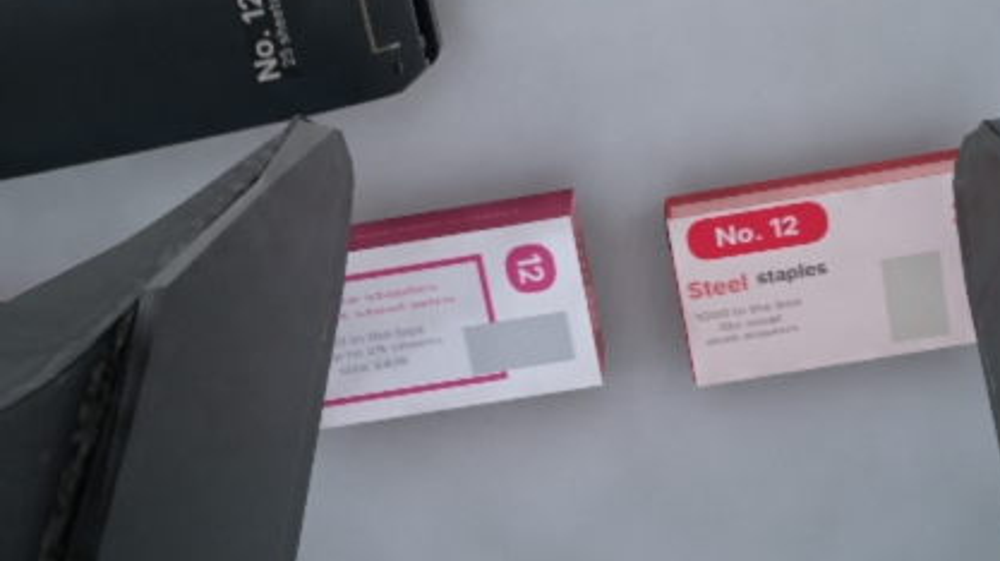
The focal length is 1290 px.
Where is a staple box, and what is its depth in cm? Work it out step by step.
Location: (854, 281)
Endpoints: (810, 172), (841, 363)
Span in pixels = √((841 − 810)² + (363 − 172)²) = 193 px
Real span ≈ 3.8 cm
Depth = focal length × real span / span in pixels = 1290 × 3.8 / 193 = 25.4 cm
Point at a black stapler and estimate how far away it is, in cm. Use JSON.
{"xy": [305, 27], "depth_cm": 21.4}
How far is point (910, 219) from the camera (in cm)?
24.6
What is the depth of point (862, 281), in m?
0.249
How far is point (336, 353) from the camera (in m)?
0.250
